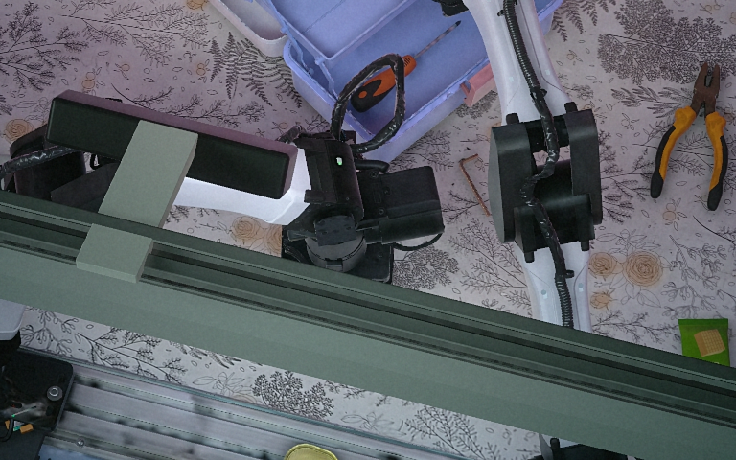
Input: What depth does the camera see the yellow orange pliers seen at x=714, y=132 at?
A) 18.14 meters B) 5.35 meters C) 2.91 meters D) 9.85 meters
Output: C
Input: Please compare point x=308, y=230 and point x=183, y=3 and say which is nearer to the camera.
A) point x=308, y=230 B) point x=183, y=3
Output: A
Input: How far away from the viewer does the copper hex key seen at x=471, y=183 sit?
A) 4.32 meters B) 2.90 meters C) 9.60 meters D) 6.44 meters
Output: B
